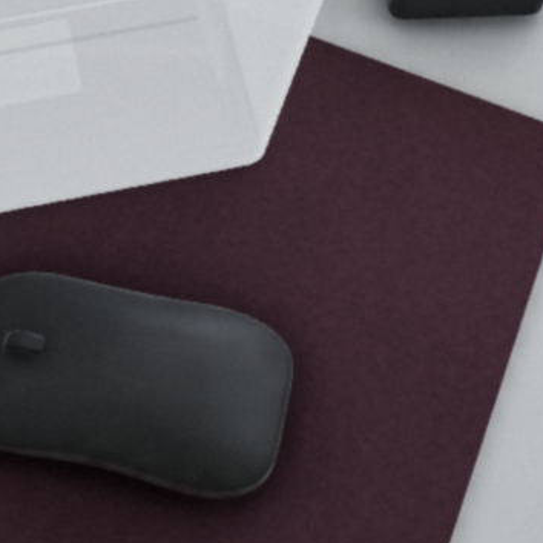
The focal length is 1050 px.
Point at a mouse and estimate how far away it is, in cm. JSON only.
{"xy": [146, 375], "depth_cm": 36.1}
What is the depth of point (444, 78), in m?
0.464
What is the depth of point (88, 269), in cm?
42.4
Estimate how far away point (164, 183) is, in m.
0.441
